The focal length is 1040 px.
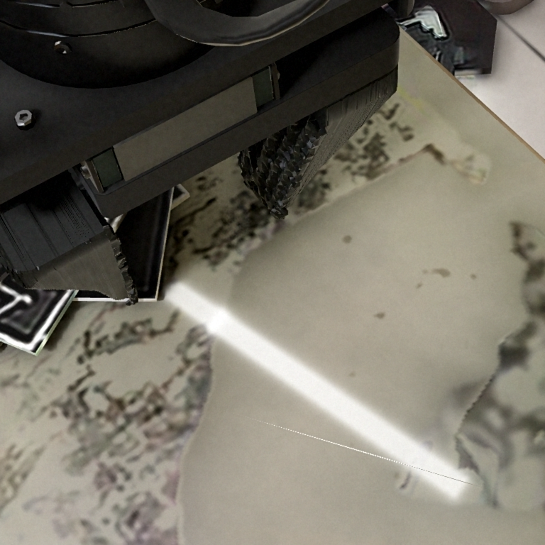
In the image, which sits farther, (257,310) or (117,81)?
(257,310)

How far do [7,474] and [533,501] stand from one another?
0.131 metres

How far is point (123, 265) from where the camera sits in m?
0.234

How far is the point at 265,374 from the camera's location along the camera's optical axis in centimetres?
27.4

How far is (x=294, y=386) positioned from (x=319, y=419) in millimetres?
11

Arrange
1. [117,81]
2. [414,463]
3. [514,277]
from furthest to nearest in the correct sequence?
[514,277] > [414,463] > [117,81]

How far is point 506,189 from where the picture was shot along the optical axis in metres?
0.296

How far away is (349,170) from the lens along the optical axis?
0.304m

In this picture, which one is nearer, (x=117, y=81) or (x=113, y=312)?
(x=117, y=81)

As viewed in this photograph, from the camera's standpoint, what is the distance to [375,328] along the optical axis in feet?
0.911

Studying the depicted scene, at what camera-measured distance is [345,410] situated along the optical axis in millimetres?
267

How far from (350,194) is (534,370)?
0.072 meters

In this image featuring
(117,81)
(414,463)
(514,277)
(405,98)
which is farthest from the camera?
(405,98)

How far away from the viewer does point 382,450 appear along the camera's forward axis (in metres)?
0.261

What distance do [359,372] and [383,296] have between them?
0.023m

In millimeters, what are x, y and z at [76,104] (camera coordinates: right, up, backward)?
(-35, 30, -187)

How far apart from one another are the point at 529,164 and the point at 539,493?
97mm

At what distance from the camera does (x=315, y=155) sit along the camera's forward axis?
0.241 metres

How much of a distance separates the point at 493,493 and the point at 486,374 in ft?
0.103

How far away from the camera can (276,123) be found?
20.9 cm

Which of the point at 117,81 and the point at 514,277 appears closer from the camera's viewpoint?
the point at 117,81

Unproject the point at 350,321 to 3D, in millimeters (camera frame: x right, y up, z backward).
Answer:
(21, -13, -279)

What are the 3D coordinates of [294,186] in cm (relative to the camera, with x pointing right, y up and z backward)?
(0.5, 2.1, -25.5)
